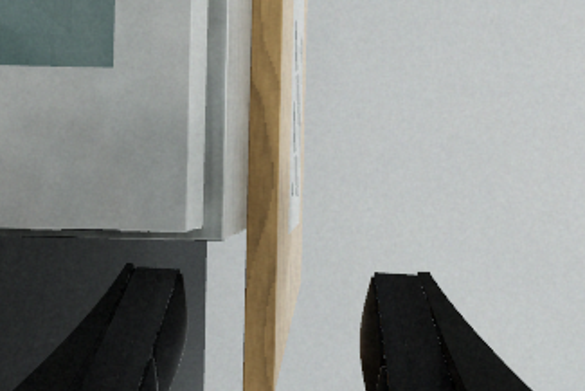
The approach-axis offset between the TCP and the spot at pixel x=216, y=386 is nine inches.
For alignment with the spot at pixel x=216, y=386, the direction of travel is left.
The spot at pixel x=431, y=63 appears at a camera distance of eighteen inches.
Measured against the claw, the spot at pixel x=431, y=63 lies right.
